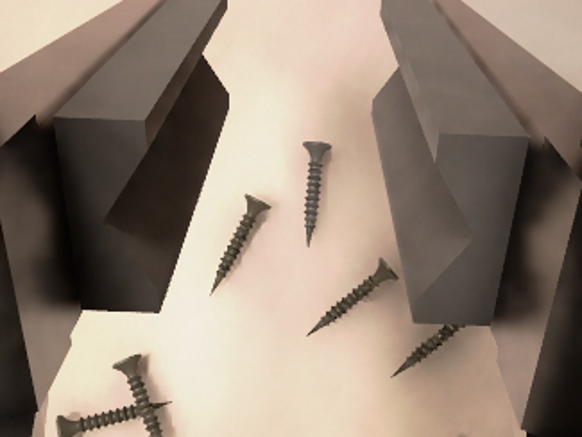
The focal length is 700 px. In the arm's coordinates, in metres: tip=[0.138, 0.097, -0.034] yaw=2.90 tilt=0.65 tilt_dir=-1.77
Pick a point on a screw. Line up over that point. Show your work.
Screw: at (314, 153)
Spot straight below the gripper: (307, 159)
Gap right in the picture ≈ 0.002 m
Gap up in the picture ≈ 0.000 m
Picture right, in the arm's axes = (cos(yaw), sin(yaw)) = (cos(2.90), sin(2.90)) = (-0.971, 0.239)
Picture up, in the arm's axes = (-sin(yaw), cos(yaw)) = (-0.239, -0.971)
Move = gap right · picture right + gap up · picture up = 0.002 · (-0.971, 0.239) + 0.000 · (-0.239, -0.971) = (-0.002, 0.000) m
Goal = tip + move = (0.138, 0.097) + (-0.002, 0.000) = (0.136, 0.097) m
Distance to move = √((-0.002)² + 0.000²) = 0.002 m
Already lined up (within 0.02 m)? 0.002 < 0.02, so yes
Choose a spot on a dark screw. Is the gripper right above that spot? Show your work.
Dark screw: at (151, 423)
Spot straight below the gripper: (307, 159)
Gap right in the picture ≈ -0.034 m
Gap up in the picture ≈ -0.066 m
Picture right, in the arm's axes = (cos(yaw), sin(yaw)) = (cos(2.90), sin(2.90)) = (-0.971, 0.239)
Picture up, in the arm's axes = (-sin(yaw), cos(yaw)) = (-0.239, -0.971)
Move = gap right · picture right + gap up · picture up = -0.034 · (-0.971, 0.239) + (-0.066) · (-0.239, -0.971) = (0.049, 0.056) m
Goal = tip + move = (0.138, 0.097) + (0.049, 0.056) = (0.187, 0.153) m
Distance to move = √(0.049² + 0.056²) = 0.074 m
Lined up (within 0.02 m)? 0.074 ≥ 0.02, so no
